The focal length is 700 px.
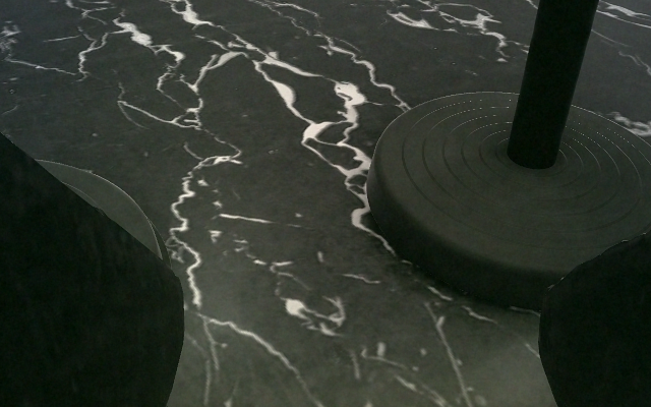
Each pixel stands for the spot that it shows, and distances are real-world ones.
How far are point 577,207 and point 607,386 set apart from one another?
0.15 m

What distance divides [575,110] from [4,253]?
0.848 ft

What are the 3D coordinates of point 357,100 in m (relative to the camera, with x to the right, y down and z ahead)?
(0.014, -0.045, 0.306)

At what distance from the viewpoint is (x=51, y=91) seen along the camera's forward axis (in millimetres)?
300

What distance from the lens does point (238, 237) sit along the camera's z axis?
23.1cm

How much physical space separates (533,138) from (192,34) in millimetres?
193

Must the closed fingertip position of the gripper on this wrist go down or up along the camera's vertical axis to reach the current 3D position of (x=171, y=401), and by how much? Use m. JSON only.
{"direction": "down", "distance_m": 0.042}

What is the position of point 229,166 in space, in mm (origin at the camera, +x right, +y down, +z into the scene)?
(-36, -14, 263)

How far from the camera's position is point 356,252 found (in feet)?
0.75

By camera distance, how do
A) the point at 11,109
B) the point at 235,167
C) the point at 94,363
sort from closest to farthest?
1. the point at 94,363
2. the point at 235,167
3. the point at 11,109

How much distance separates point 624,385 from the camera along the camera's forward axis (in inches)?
3.09

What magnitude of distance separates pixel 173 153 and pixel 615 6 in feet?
0.92

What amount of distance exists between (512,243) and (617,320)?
0.13 metres

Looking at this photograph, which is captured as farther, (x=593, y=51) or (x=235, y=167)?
(x=593, y=51)

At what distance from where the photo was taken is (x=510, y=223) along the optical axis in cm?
21.6

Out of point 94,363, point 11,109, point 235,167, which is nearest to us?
point 94,363

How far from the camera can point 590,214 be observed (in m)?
0.22

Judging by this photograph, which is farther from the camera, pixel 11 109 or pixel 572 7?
pixel 11 109

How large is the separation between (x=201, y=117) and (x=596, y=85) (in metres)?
0.18

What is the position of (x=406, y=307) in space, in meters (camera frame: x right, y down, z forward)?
(0.024, 0.031, 0.210)

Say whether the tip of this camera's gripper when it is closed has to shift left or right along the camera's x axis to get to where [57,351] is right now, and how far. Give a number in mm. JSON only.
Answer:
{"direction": "left", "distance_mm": 28}

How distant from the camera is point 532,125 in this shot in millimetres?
226

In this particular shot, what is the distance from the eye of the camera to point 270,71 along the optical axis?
32.3 cm

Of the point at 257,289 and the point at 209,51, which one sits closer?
the point at 257,289

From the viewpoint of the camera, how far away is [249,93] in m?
0.31

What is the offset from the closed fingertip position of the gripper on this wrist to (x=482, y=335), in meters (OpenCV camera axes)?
(0.040, 0.029, 0.101)

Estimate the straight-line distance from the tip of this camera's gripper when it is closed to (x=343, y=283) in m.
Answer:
0.12
